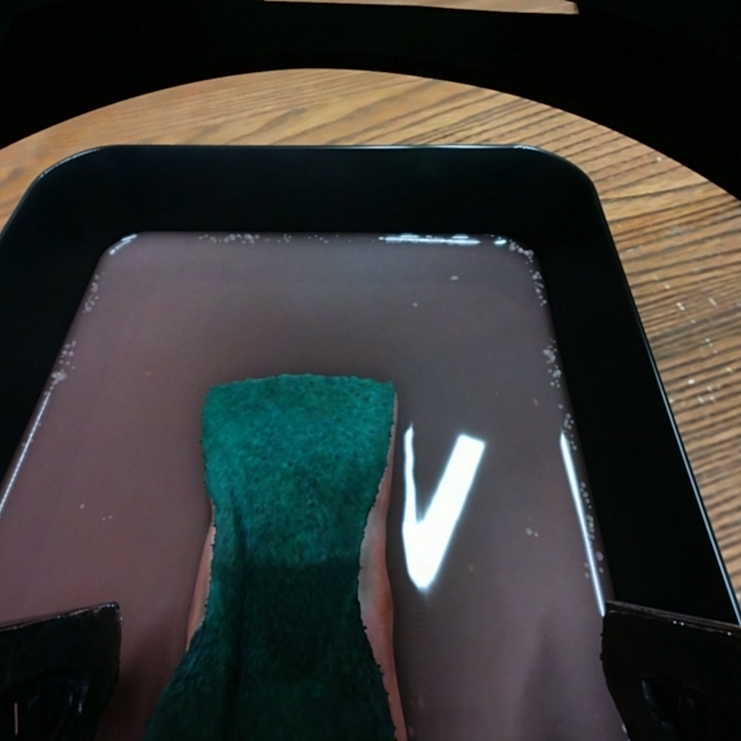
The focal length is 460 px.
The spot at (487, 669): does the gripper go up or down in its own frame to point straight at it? down
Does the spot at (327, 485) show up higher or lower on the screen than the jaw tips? higher
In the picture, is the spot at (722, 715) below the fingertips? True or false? true
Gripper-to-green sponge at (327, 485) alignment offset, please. left by 0.7cm; up by 2.3cm
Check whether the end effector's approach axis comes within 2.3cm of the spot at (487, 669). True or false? false
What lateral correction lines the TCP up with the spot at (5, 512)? left by 10.1cm
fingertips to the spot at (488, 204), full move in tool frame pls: right by 4.9cm; up by 11.2cm; forward by 8.8cm
